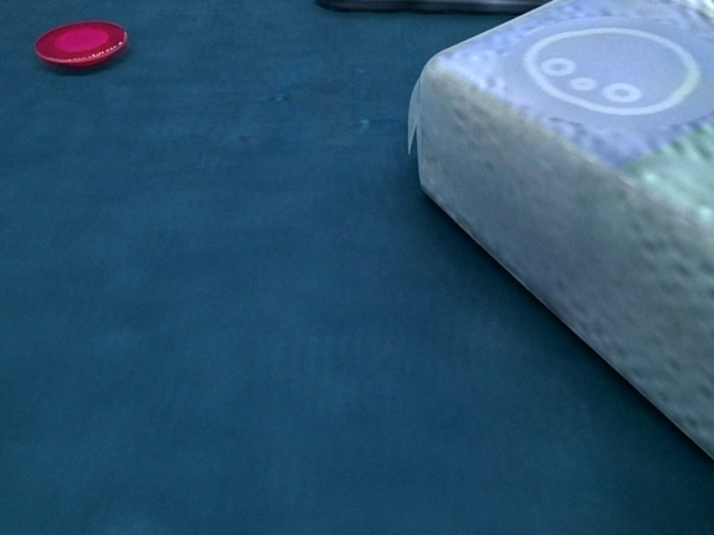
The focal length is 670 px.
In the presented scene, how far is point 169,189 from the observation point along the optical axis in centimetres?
17.9

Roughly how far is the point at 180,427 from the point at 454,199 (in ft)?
0.258

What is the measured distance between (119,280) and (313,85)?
98mm

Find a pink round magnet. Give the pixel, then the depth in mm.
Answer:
(84, 41), 227 mm

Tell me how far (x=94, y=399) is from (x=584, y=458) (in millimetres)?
93

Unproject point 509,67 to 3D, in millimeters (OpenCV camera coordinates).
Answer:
(31, -41, 138)

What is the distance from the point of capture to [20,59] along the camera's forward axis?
232 mm

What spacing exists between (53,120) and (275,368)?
120 mm

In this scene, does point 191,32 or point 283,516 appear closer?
point 283,516

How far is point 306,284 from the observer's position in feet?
0.501

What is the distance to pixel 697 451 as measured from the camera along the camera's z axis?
12.2 cm

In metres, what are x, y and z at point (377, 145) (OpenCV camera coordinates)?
(0.006, -0.035, 0.193)

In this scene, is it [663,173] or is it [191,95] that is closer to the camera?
[663,173]

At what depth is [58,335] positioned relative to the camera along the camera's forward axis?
14.2cm

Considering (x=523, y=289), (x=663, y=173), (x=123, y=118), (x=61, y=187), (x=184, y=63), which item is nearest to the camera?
(x=663, y=173)

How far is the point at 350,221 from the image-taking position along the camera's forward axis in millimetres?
169

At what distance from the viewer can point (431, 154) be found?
0.157 metres

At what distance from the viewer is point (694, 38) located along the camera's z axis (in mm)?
140
